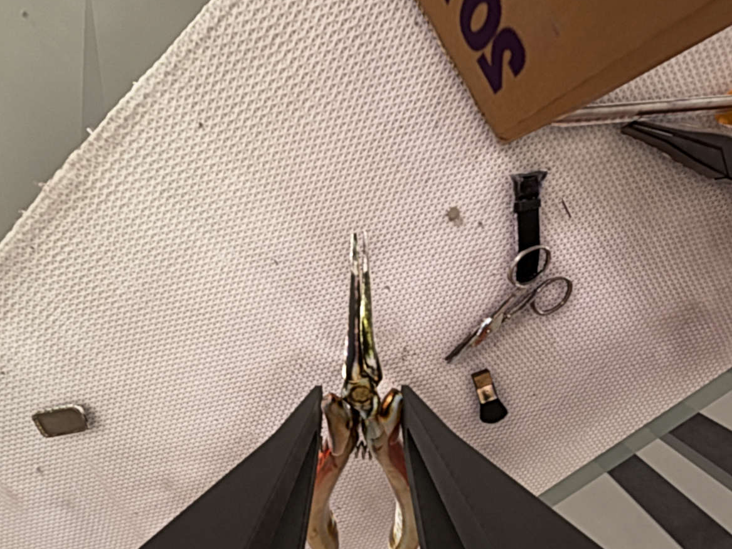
What is the distance between the camera and the needle-nose pliers near (403, 534)?
=> 104 mm
From the camera's point of view, is the small black brush near (494, 405) more than 80 mm away? (Y/N)
=> Y
depth from camera for pixel (82, 259)
=> 127 mm
What is the distance between the camera and the small silver scissors near (495, 320)?
=> 144 mm
What is the distance between the small dark rectangular block near (67, 425) and the needle-nose pliers near (403, 534), measured point to point?
=> 203 mm
